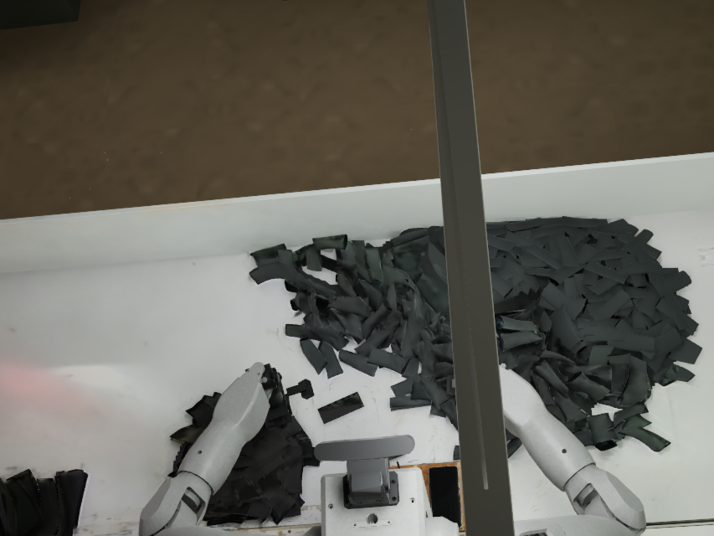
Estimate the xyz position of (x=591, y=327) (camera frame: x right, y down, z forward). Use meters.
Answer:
(0.595, 0.152, 2.914)

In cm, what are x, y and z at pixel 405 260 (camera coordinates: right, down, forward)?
(13.3, -2.2, 314.3)

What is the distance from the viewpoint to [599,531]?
2229 millimetres

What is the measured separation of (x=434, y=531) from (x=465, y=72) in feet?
2.71

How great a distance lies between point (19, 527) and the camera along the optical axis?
293.8cm

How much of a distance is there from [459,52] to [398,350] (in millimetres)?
1390

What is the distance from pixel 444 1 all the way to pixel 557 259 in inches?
52.13

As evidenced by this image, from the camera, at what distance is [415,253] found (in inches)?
124.31

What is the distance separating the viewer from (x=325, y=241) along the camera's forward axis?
3.24 meters

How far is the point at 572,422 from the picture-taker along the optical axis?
2.85 metres

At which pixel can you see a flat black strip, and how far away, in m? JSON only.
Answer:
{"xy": [349, 402], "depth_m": 3.032}

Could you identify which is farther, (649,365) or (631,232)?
(631,232)

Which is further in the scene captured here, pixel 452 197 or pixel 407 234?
pixel 407 234

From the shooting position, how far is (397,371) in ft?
9.99

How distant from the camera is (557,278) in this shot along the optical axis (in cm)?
298.3

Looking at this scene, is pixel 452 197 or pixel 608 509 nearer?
pixel 452 197

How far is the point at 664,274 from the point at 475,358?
1.69 m

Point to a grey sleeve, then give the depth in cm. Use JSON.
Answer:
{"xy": [312, 358], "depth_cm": 310.7}

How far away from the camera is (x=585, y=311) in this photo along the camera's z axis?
2957mm
